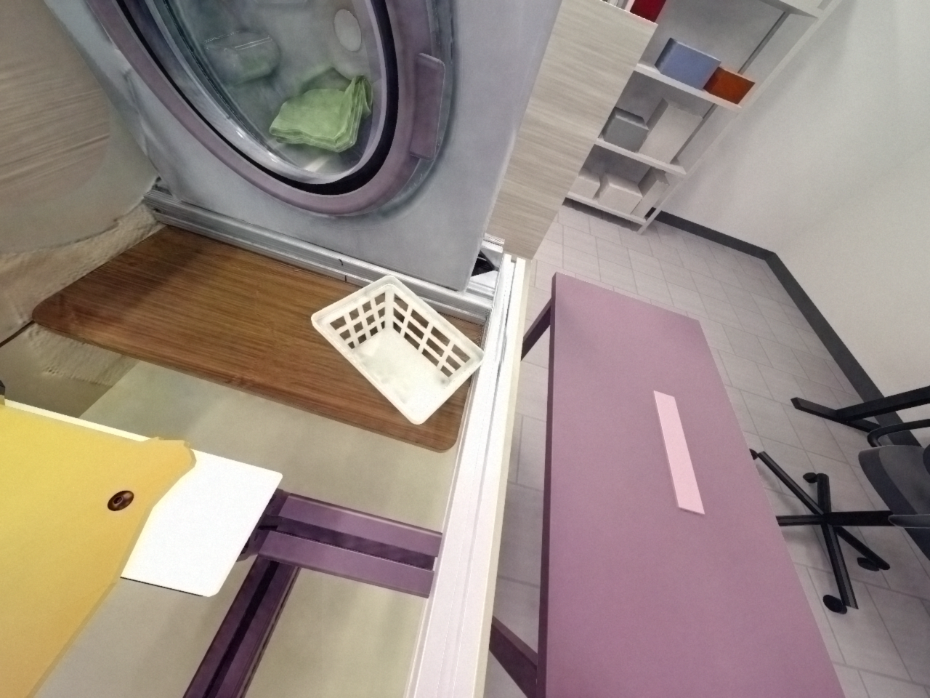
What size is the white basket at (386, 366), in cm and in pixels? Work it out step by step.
True span ~ 15.1 cm
Edges: (352, 293), (453, 392)
Span in pixels = sqrt((453 - 352)**2 + (392 - 293)**2) = 141 px
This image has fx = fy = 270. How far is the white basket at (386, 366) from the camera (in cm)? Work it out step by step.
Depth = focal length * true span / span in pixels = 270 * 15.1 / 141 = 28.9 cm
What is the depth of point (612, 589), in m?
0.363
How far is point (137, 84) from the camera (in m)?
0.239
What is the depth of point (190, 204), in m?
0.333
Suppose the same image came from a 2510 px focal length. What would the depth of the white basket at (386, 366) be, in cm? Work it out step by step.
Depth = focal length * true span / span in pixels = 2510 * 15.1 / 141 = 268.8 cm
